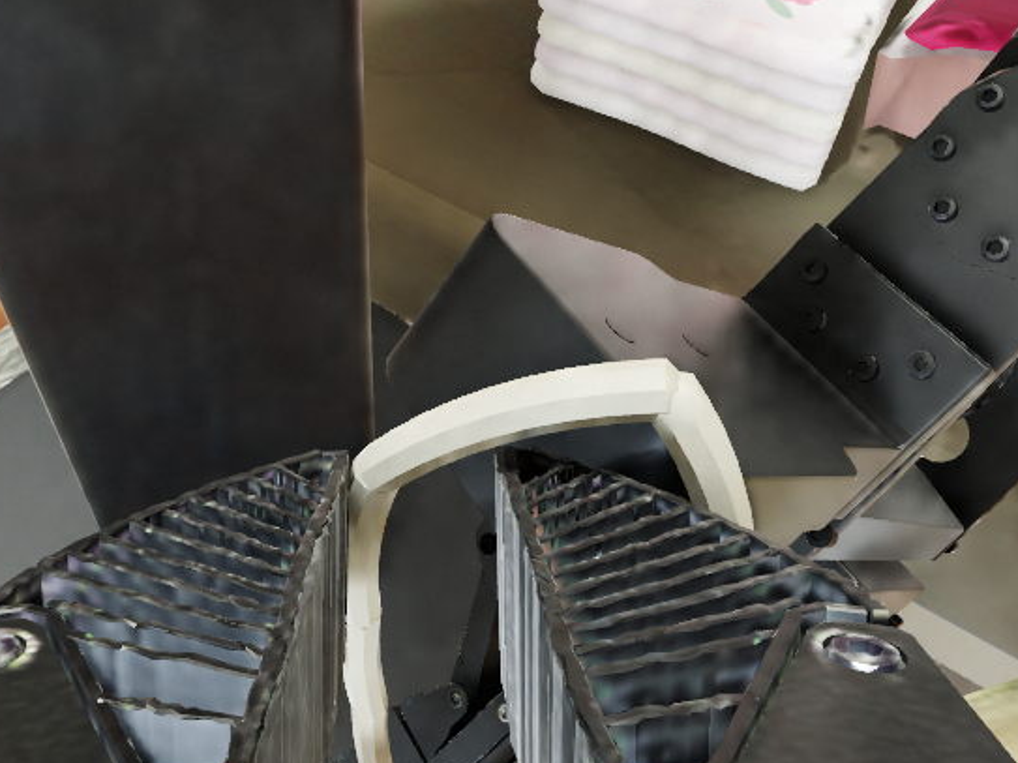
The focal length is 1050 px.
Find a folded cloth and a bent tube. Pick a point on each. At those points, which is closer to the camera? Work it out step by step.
Folded cloth: at (683, 100), depth ≈ 84.3 cm
Bent tube: at (454, 430), depth ≈ 10.8 cm
Compare the depths: 10.8 < 84.3
Closer to the camera: bent tube
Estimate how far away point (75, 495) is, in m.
0.738
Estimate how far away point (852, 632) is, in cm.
7.8
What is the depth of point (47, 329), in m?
0.401
